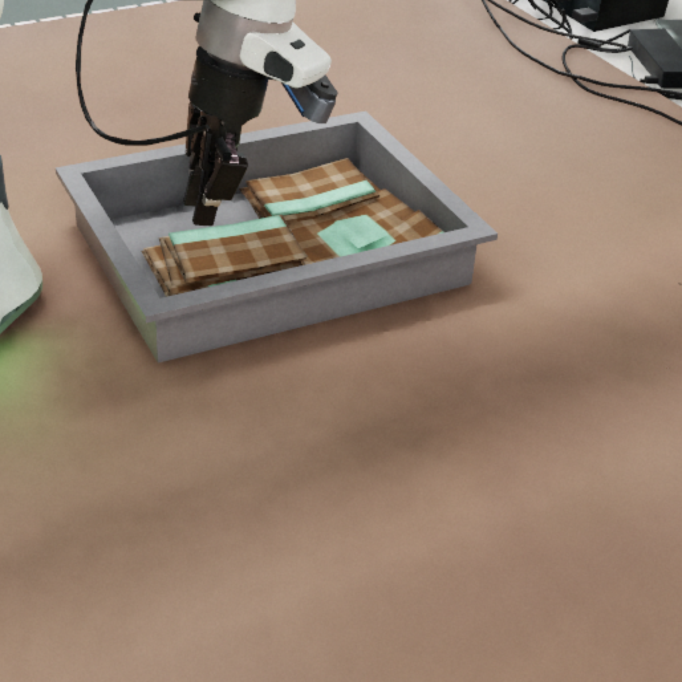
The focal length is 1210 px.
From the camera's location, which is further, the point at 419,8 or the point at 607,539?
the point at 419,8

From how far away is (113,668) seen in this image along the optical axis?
34.42 inches

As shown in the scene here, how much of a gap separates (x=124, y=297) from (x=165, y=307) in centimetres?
12.2

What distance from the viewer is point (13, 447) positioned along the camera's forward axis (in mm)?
1055

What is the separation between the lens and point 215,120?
120.4 cm

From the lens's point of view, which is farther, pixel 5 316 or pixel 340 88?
pixel 340 88

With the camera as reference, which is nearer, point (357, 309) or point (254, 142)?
point (357, 309)

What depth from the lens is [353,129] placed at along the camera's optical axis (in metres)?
1.435

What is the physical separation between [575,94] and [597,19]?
25.1cm

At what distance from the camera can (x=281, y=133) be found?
139.9 centimetres

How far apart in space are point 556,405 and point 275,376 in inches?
10.53

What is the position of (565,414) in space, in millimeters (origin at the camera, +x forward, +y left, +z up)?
(1130, -210, -69)

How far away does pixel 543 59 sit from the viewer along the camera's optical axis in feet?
5.813

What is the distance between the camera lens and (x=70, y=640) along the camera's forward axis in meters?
0.892

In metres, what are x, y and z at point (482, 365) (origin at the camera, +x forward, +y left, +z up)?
(1.183, -0.138, -0.024)

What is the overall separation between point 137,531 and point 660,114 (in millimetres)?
999

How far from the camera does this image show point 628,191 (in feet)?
4.829
